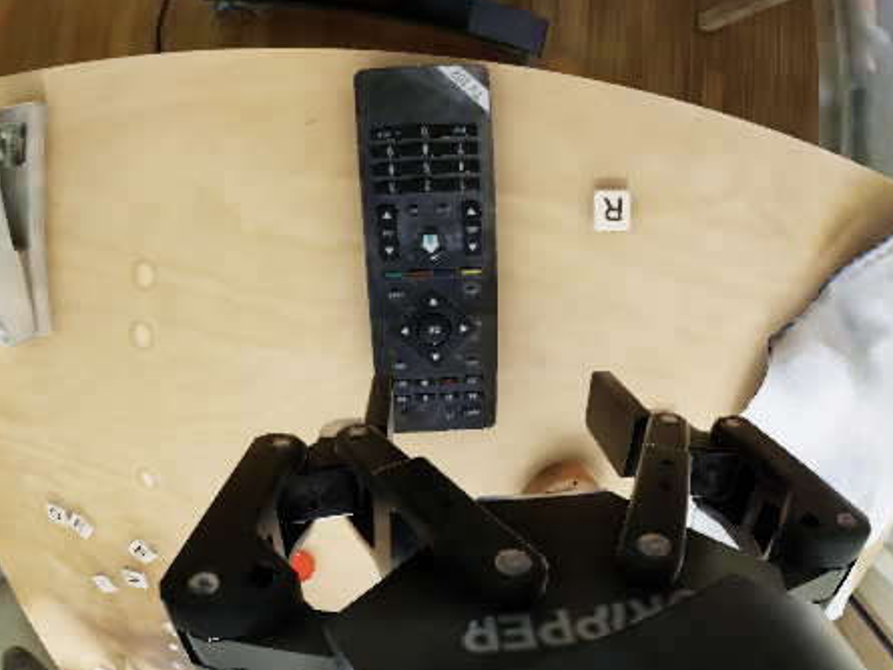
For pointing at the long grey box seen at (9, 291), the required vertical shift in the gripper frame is up.
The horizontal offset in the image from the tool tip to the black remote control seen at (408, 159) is 30 mm to the left.
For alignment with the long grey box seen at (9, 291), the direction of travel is left.
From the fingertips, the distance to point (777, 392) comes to 182 mm.
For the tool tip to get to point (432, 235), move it 20 mm to the left, 50 mm up and 37 mm forward.
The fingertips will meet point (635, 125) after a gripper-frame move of 78 mm to the right, 103 mm up and 62 mm forward.
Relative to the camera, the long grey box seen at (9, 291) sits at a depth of 202 mm.
